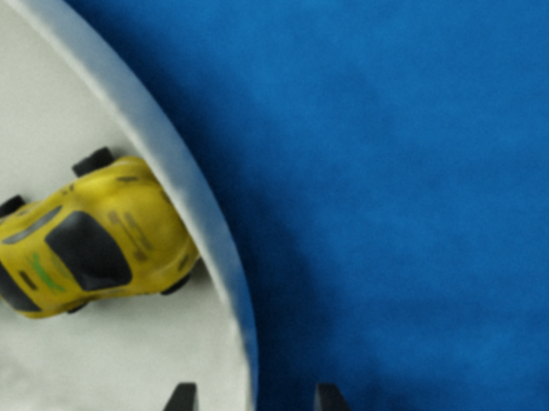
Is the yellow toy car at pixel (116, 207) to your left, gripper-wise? yes
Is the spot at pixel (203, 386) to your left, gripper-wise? yes
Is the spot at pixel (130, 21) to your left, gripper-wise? yes
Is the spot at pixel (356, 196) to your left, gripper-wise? no
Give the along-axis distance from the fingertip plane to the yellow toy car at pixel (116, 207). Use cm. Roughly 2.0 cm ahead of the tips.
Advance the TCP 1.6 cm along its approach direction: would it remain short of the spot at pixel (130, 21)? yes
